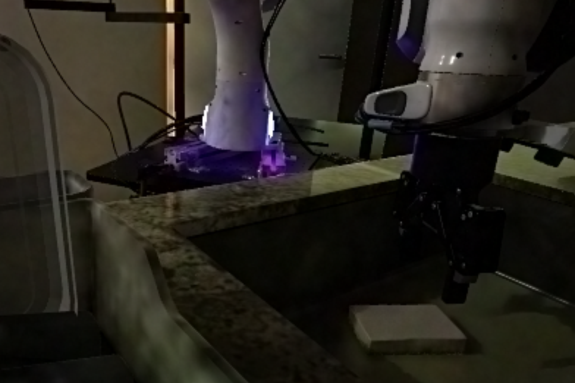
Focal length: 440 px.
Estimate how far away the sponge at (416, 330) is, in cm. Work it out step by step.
Real span ≈ 12.0 cm
Edges: (353, 330), (460, 330)
Span in pixels = 460 − 353 = 107 px
Distance from the camera = focal length × real span ÷ span in pixels = 440 × 12.0 ÷ 107 = 49.3 cm
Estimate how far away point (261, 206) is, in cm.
48.5
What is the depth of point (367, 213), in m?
0.59
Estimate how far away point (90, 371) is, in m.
0.17
